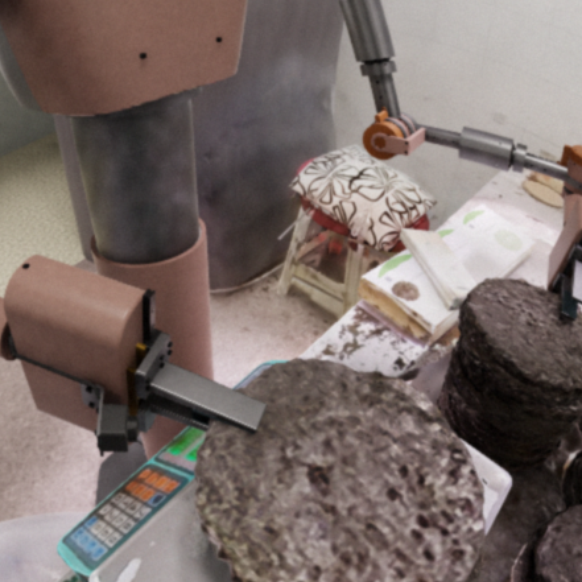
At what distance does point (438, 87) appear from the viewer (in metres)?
1.701

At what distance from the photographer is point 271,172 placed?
169.5 centimetres

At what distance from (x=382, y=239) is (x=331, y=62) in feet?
2.795

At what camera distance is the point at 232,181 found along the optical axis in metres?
1.602

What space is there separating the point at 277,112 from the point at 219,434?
148.1cm

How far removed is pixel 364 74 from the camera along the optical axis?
0.761m

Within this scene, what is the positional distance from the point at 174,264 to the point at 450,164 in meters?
1.494

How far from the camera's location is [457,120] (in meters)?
1.724

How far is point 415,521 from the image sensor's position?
0.893ft

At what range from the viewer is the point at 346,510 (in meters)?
0.269

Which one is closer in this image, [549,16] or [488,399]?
[488,399]

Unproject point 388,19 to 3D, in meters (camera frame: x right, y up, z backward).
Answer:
(0.398, 1.071, -1.666)

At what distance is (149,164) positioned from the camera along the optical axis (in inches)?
22.34

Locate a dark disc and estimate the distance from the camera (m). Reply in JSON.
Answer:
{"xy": [387, 503], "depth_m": 0.278}

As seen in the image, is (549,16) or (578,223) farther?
(549,16)

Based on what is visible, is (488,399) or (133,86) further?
(488,399)

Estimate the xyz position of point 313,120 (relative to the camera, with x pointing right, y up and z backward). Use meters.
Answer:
(0.100, 0.663, -1.801)

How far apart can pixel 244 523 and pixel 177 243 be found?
1.573ft
